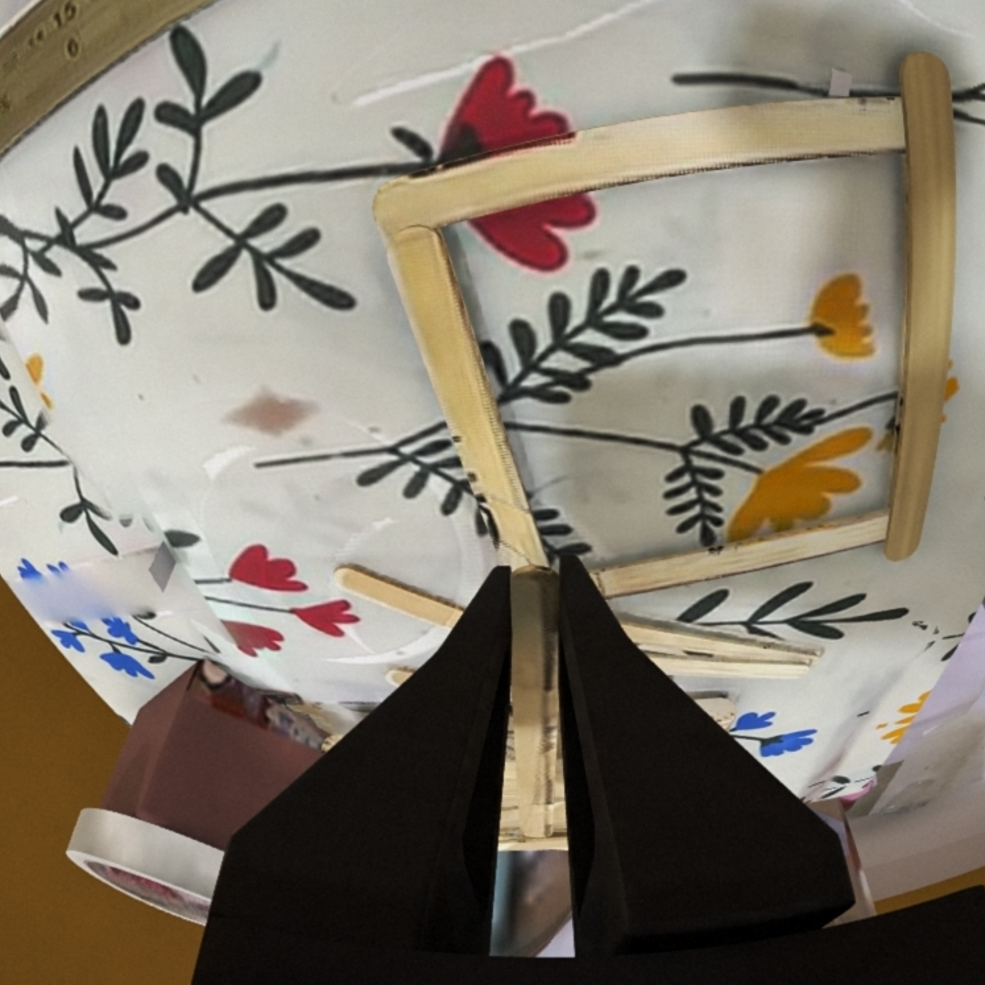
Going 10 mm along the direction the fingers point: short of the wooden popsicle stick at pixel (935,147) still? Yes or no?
Yes
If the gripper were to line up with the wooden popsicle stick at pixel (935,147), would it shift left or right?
Right
